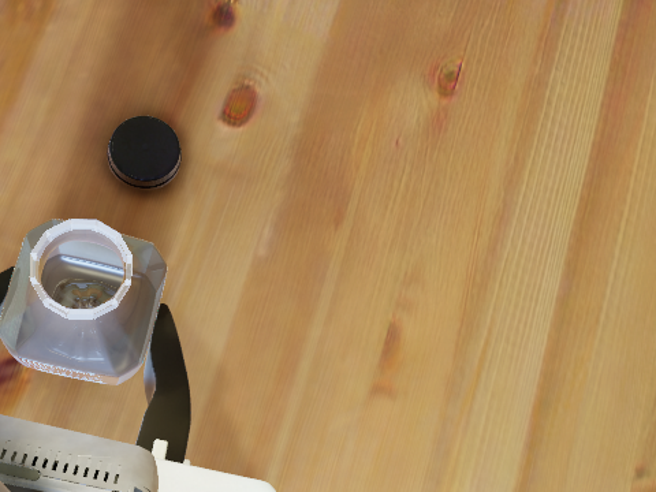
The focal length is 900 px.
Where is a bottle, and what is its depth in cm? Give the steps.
Location: (52, 316)
Edges: (11, 279), (155, 319)
Span in the image = √((155 − 11)² + (319 − 279)²) = 149 px
Real span ≈ 6.4 cm
Depth = focal length × real span ÷ span in the image = 900 × 6.4 ÷ 149 = 38.7 cm
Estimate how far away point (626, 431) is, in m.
0.594
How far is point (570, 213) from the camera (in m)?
0.613
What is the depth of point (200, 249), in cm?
53.3
